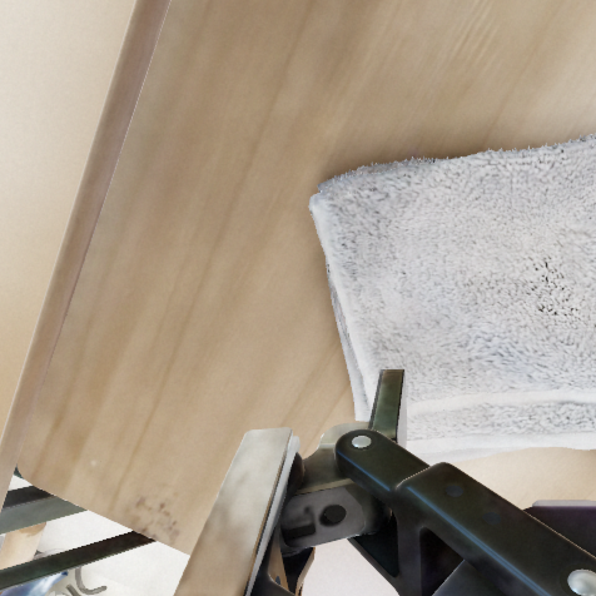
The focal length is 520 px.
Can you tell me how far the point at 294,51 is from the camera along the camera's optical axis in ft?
0.905

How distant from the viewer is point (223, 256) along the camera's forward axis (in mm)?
316

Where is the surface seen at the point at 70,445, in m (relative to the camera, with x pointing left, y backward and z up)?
(0.147, -0.385, -0.104)

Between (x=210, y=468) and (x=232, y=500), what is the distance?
29.0 centimetres

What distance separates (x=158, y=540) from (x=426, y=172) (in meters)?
0.325

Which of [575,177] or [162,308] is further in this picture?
[162,308]

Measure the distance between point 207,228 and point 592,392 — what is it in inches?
9.07

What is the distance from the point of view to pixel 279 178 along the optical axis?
11.61 inches

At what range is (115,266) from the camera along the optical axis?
13.17 inches

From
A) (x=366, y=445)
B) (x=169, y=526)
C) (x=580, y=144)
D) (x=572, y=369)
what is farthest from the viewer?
(x=169, y=526)

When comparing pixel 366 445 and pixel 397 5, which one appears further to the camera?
pixel 397 5

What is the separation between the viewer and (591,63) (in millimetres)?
240

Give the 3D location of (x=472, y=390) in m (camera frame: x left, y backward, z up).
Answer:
(-0.101, -0.282, -0.053)

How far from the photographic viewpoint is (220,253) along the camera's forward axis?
1.036 feet

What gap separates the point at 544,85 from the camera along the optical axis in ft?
0.813

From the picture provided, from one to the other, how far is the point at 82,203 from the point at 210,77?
13.4 cm

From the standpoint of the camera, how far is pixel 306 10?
0.269 m
